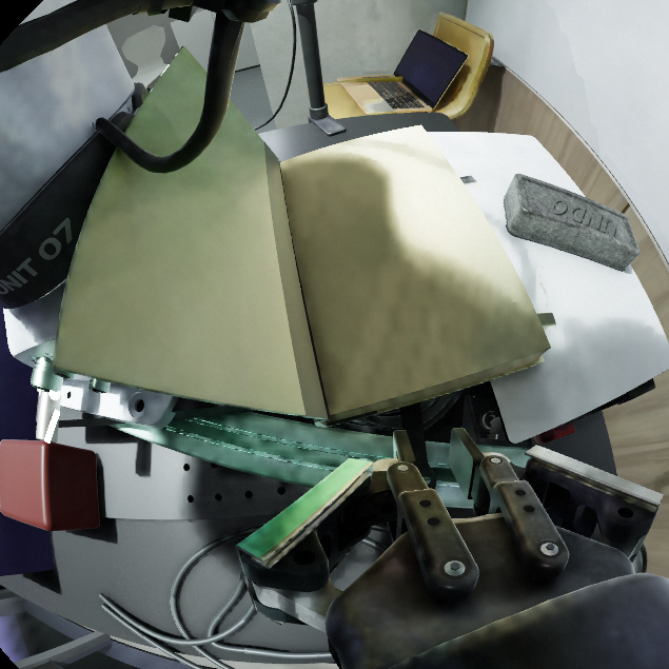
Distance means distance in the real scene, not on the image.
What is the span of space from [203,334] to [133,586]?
28.2cm

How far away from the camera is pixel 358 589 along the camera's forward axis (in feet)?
0.193

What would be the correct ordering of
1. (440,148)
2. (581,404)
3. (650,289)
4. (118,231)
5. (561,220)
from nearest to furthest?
1. (118,231)
2. (581,404)
3. (561,220)
4. (440,148)
5. (650,289)

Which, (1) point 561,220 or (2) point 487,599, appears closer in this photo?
(2) point 487,599

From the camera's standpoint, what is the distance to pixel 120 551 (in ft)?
0.661

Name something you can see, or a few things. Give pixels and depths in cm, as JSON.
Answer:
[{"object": "cable coil", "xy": [196, 645], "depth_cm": 15.6}, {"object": "laptop", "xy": [431, 56], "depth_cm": 69.6}, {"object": "red box", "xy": [65, 483], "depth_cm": 17.9}]

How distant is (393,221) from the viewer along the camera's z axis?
198mm

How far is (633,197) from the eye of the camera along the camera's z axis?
0.369 m

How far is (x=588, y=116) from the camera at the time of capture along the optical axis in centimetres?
41.0

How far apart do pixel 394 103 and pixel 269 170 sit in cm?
80.1

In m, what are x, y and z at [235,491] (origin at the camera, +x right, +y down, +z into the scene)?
(-0.075, 0.115, 0.211)

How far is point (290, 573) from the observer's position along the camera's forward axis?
63mm

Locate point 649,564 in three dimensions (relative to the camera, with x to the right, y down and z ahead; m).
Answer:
(0.647, 0.477, 0.303)

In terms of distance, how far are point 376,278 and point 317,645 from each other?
0.894ft

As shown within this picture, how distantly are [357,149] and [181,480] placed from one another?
30.0 centimetres

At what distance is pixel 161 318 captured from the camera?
82mm

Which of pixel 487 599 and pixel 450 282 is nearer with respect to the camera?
pixel 487 599

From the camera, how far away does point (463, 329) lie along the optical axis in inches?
6.44
